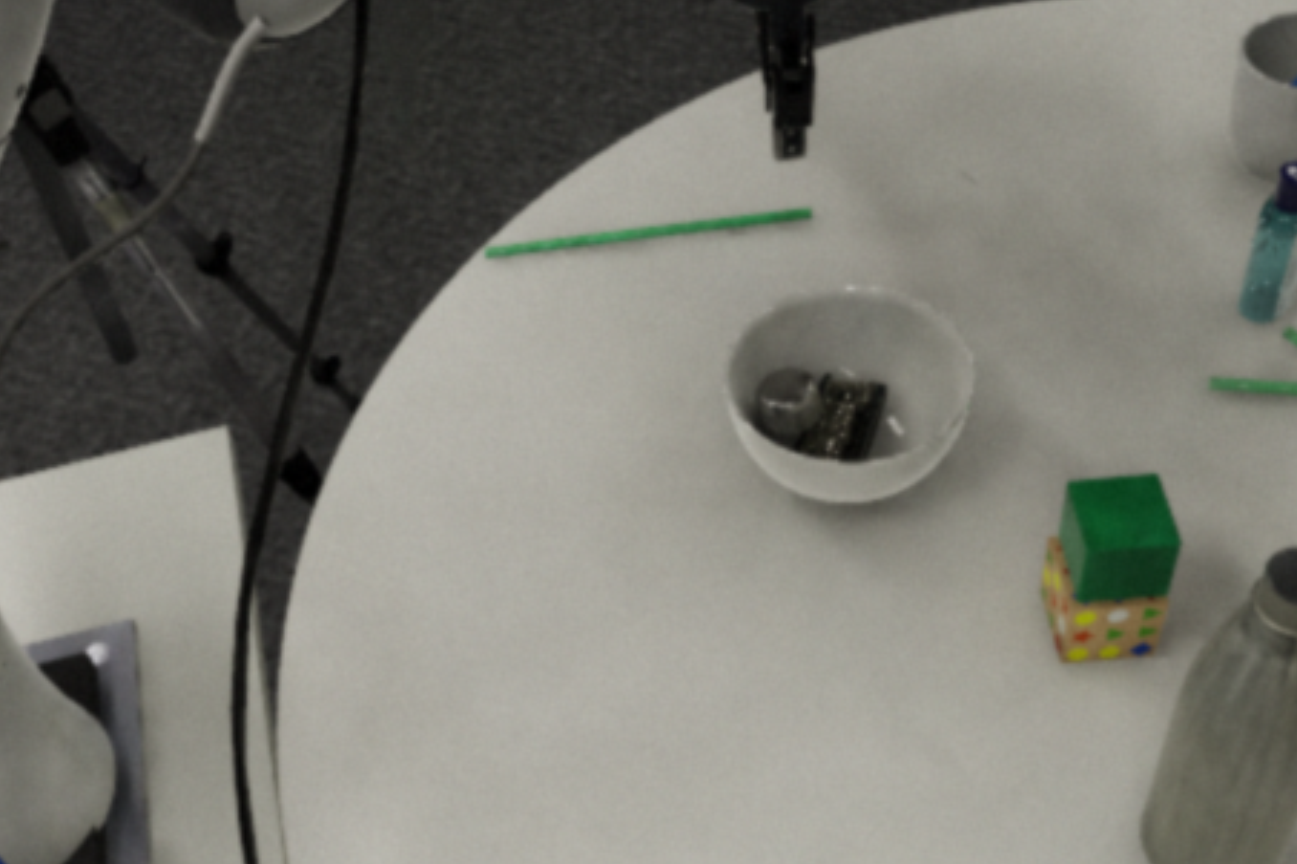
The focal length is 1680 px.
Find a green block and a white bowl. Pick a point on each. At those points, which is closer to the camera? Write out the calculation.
Green block: pixel (1120, 561), depth ≈ 90.9 cm
White bowl: pixel (919, 377), depth ≈ 109.5 cm
Comparison: 90.9 < 109.5
Closer: green block
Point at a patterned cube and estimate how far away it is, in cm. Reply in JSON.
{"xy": [1140, 627], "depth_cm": 94.9}
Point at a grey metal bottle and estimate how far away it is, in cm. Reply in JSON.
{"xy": [1266, 684], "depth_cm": 73.1}
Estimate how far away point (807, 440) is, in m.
1.078
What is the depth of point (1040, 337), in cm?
114.7
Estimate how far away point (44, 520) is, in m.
1.168
